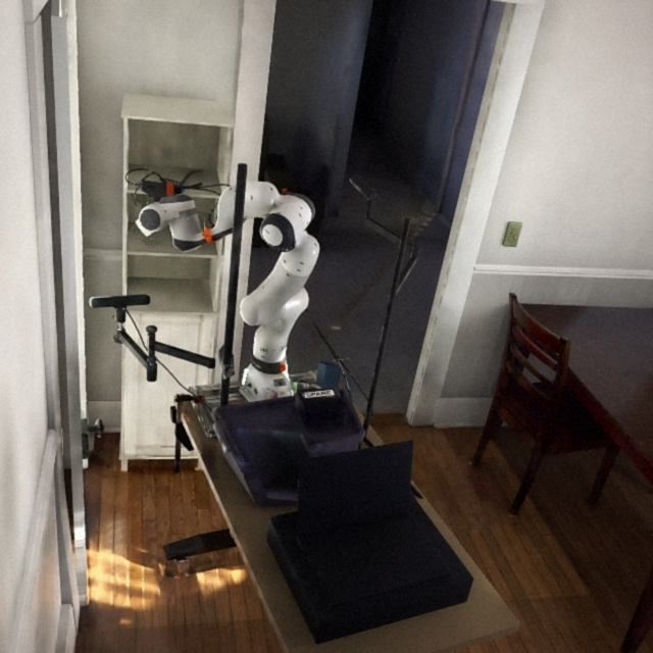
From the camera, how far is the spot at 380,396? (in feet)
13.9 feet.
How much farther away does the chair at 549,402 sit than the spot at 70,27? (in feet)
2.6 feet.
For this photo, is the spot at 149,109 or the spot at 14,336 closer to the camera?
The spot at 14,336.
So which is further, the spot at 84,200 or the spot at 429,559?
The spot at 84,200.
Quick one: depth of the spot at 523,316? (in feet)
10.7 feet.
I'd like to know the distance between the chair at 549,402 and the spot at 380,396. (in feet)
3.9 feet.
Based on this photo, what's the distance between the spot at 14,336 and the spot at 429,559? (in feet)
3.8 feet.
